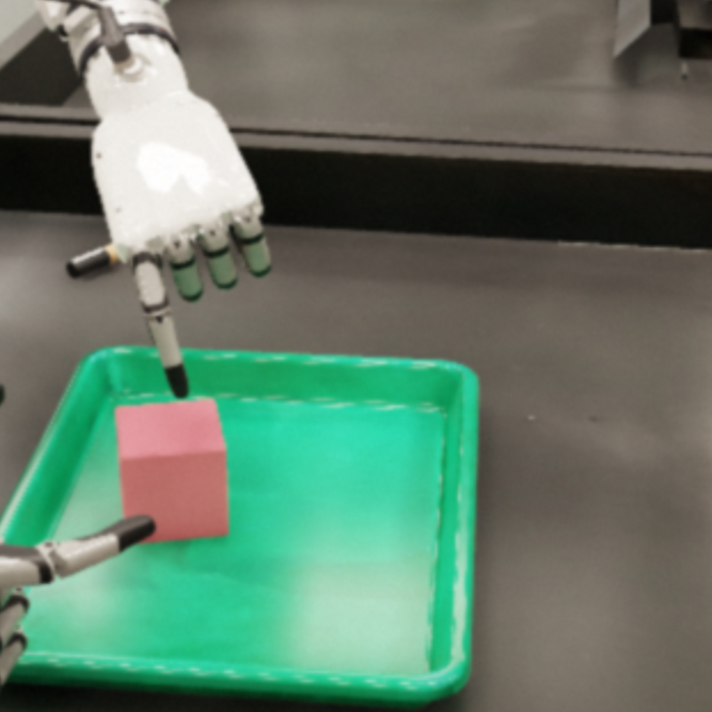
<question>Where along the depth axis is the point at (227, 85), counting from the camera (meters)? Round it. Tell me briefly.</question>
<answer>1.69 m or so.</answer>
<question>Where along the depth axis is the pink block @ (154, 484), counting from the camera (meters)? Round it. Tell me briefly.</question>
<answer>0.91 m or so.</answer>
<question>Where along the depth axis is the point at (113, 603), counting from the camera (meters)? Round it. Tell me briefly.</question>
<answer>0.88 m or so.</answer>
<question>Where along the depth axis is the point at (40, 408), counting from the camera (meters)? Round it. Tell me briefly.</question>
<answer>1.07 m or so.</answer>
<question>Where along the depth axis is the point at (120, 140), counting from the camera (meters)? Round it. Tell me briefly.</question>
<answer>0.88 m or so.</answer>
